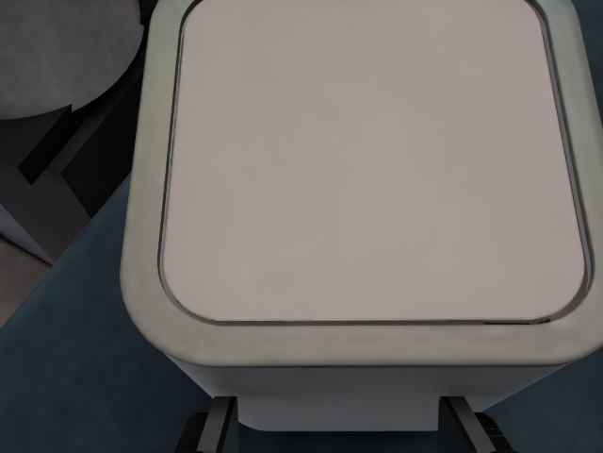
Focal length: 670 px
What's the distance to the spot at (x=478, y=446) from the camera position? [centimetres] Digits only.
17.1
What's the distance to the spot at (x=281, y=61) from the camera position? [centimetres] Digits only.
20.8
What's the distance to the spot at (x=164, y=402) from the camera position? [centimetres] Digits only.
34.3
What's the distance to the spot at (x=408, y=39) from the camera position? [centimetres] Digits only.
21.1
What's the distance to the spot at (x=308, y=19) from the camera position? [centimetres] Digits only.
21.5
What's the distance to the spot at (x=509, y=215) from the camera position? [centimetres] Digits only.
18.5
